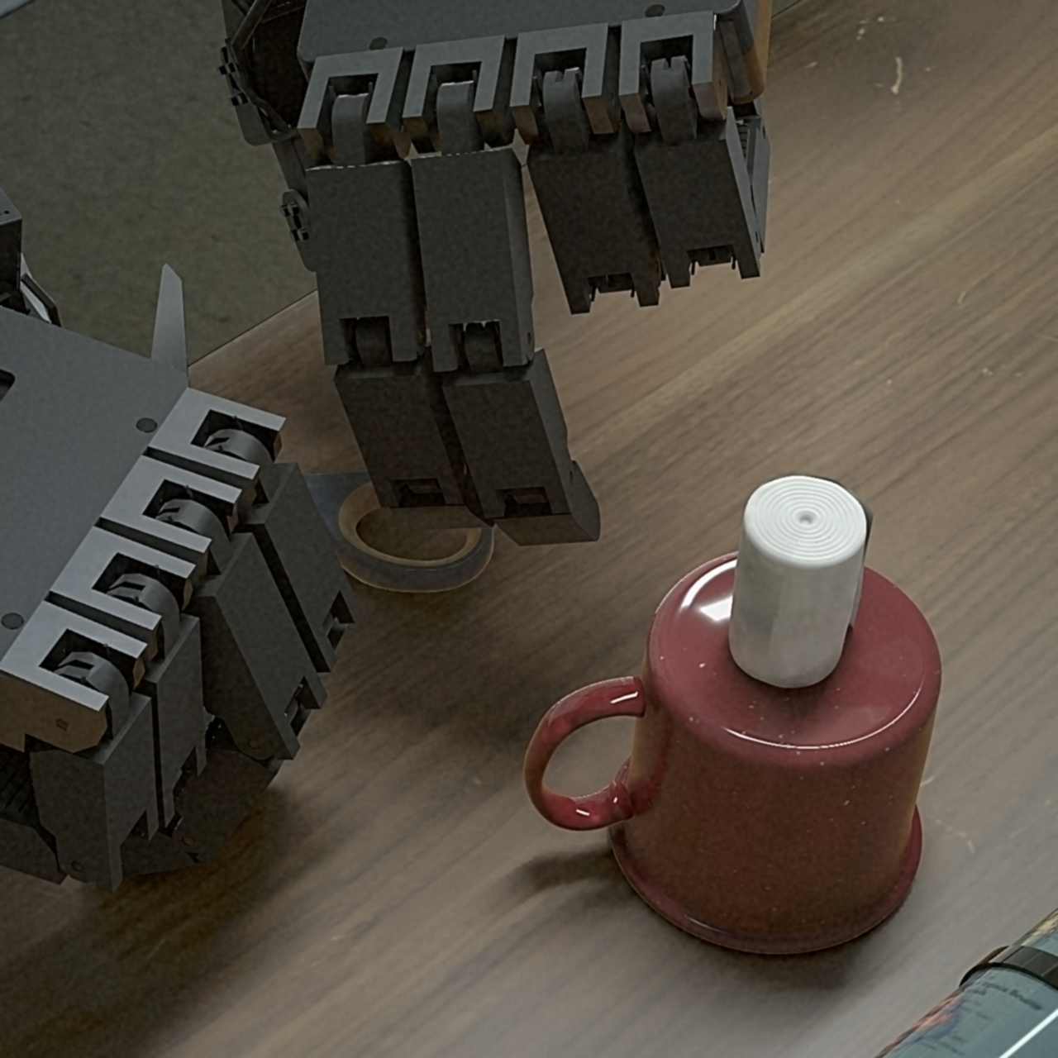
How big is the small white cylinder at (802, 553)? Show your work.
Actual size ~ 5.9 cm
Edge pixels: (780, 686), (815, 476)
Size in pixels = sqrt((815 - 780)**2 + (686 - 476)**2) = 213 px
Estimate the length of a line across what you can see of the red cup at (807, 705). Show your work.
Actual size ~ 11.5 cm
Edge pixels: (645, 901), (902, 591)
Size in pixels = sqrt((902 - 645)**2 + (901 - 591)**2) = 403 px
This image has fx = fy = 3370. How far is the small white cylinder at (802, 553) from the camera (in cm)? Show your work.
Distance = focal length * actual size / size in pixels = 3370 * 5.9 / 213 = 93.3 cm
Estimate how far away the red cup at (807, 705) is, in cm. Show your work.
Distance = focal length * actual size / size in pixels = 3370 * 11.5 / 403 = 96.2 cm
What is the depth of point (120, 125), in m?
2.51
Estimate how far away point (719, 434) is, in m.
1.09
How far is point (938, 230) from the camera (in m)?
1.17
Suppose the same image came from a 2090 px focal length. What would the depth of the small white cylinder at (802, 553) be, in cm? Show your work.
Distance = focal length * actual size / size in pixels = 2090 * 5.9 / 213 = 57.9 cm
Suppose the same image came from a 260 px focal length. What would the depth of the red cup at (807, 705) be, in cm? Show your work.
Distance = focal length * actual size / size in pixels = 260 * 11.5 / 403 = 7.4 cm
